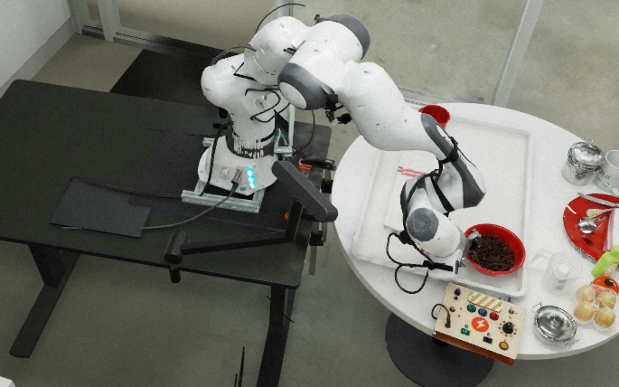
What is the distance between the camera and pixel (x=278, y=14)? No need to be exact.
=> 3.1 meters
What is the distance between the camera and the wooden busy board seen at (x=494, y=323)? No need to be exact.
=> 1.6 meters
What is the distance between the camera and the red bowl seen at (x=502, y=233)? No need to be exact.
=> 1.8 meters
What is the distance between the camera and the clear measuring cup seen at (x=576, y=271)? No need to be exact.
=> 1.7 meters
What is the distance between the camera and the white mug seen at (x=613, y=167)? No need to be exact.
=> 1.9 meters
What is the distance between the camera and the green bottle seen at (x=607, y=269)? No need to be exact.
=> 1.7 meters
